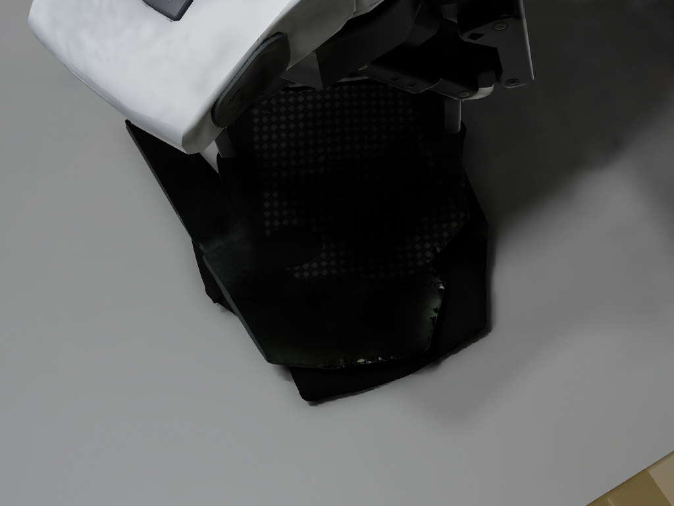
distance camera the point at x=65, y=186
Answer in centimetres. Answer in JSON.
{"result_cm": 72.6}
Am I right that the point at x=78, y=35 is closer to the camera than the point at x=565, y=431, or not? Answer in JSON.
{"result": true}
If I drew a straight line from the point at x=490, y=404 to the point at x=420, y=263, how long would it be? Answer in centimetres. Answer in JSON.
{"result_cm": 7.3}
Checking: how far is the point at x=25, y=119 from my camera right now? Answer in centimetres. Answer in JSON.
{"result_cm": 73.9}
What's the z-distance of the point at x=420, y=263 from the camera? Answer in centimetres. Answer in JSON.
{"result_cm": 67.5}
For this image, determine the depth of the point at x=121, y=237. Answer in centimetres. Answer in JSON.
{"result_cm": 71.6}
